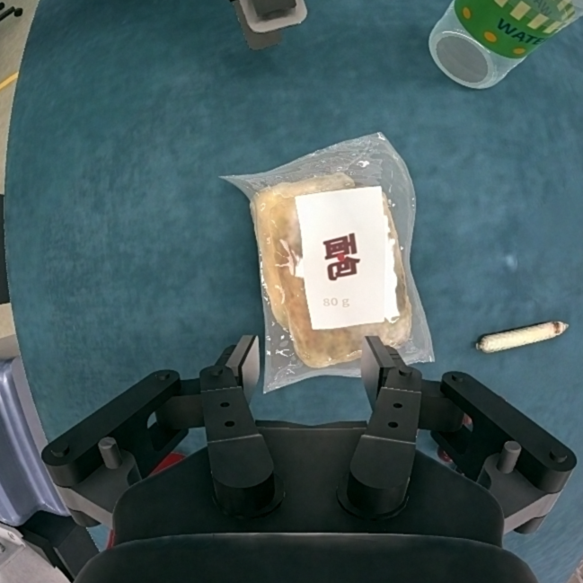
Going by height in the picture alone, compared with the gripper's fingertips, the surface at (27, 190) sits higher.
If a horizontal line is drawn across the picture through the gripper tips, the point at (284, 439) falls below it.
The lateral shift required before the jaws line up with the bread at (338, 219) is 1.3 centimeters right.
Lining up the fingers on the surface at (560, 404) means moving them 24.0 centimeters right and 8.5 centimeters down.
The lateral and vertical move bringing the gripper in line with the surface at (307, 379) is 0.0 centimeters left and 4.7 centimeters down.
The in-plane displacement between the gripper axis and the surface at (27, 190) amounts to 25.8 centimeters left and 10.5 centimeters up.
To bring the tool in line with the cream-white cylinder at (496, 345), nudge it right.
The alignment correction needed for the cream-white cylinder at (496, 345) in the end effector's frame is 13.8 centimeters right and 1.8 centimeters down.
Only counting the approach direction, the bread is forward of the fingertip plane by 2.9 centimeters.
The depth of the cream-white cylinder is 19.9 centimeters.
